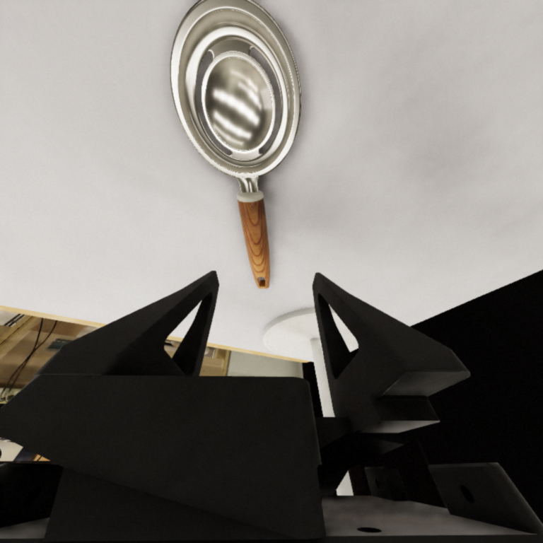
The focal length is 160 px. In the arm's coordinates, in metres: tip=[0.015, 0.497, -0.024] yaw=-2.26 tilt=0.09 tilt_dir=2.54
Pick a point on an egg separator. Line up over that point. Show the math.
Egg separator: at (231, 100)
Where the gripper would land: (266, 237)
Error right in the image ≈ -0.022 m
Error up in the image ≈ 0.091 m
Image right, in the arm's axes = (cos(yaw), sin(yaw)) = (cos(-2.26), sin(-2.26)) = (-0.636, -0.772)
Image up, in the arm's axes = (-sin(yaw), cos(yaw)) = (0.772, -0.636)
Move = error right × image right + error up × image up = -0.022 × (-0.636, -0.772) + 0.091 × (0.772, -0.636) = (0.084, -0.041) m
Target = tip + move = (0.015, 0.497) + (0.084, -0.041) = (0.099, 0.456) m
Length of the move = √(0.084² + (-0.041)²) = 0.093 m
Already lined up (within 0.02 m)? 0.093 ≥ 0.02, so no
